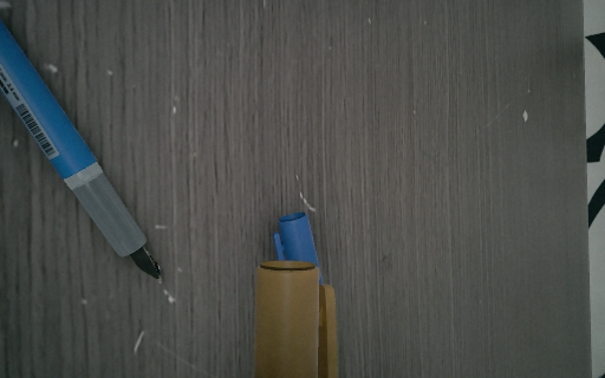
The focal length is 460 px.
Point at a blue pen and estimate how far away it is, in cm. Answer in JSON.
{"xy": [106, 212], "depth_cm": 14.5}
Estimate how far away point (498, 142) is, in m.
0.310
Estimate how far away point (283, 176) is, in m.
0.201
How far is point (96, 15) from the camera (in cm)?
15.5
